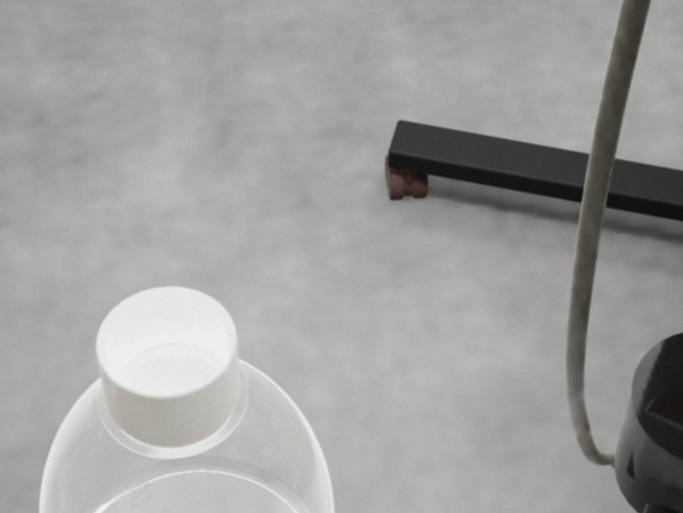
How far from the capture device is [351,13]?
212.7 centimetres

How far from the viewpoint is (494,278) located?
1817 millimetres

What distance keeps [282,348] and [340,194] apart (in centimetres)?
25.4

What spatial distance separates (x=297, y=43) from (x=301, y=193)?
28.3 cm

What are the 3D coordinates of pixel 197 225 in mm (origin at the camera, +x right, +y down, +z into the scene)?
(-180, -39, 1867)

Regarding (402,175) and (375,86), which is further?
(375,86)

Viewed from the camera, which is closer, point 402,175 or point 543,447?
point 543,447

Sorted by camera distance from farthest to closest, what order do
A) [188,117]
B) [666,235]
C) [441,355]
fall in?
[188,117], [666,235], [441,355]

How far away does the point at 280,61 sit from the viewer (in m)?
2.061

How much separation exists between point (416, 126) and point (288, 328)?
1.010 feet

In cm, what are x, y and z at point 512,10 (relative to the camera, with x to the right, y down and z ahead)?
(24.5, -35.1, 213.5)

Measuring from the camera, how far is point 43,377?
1715mm

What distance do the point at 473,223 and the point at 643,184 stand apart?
216 mm

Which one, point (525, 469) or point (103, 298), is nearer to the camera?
point (525, 469)

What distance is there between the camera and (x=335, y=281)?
1812 millimetres

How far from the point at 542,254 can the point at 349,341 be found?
27.5 cm

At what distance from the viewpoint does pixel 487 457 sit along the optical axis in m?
1.653

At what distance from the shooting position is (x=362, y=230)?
6.116 ft

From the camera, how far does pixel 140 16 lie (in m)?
2.117

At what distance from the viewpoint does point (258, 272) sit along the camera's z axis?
5.969 ft

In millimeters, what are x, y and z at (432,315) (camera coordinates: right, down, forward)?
(108, 71, 1779)

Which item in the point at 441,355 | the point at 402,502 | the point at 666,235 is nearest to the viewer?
the point at 402,502

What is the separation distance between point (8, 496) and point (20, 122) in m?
0.572
